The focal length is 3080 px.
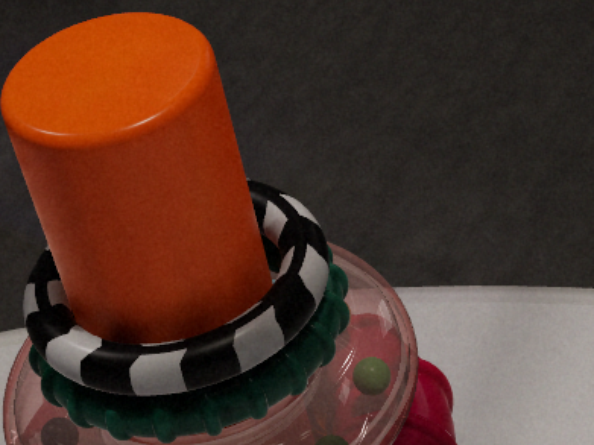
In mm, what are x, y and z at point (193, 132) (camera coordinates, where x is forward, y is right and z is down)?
(559, -19, -16)

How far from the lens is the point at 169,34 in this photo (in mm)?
572

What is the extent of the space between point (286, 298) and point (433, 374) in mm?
59

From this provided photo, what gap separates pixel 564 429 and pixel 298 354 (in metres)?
0.179

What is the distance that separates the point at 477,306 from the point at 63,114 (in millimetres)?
256

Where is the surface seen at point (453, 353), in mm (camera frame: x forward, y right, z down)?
(783, 40, 33)

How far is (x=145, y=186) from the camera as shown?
55.9cm

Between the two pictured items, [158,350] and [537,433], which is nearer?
[158,350]

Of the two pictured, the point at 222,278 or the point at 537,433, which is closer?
the point at 222,278

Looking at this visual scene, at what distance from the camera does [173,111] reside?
1.819ft

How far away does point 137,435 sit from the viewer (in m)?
0.586

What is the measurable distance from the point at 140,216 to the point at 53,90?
2.8cm

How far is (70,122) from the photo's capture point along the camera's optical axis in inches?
21.90

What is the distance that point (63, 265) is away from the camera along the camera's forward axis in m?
0.580

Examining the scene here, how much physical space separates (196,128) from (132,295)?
1.42 inches

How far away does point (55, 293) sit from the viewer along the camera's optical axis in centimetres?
59.7

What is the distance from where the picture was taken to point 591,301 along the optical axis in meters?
0.787

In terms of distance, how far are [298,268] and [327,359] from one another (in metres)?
0.019

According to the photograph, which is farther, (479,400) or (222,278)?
(479,400)

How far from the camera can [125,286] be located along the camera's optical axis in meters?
0.573

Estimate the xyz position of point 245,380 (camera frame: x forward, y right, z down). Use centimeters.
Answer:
(58.1, -1.0, 3.0)
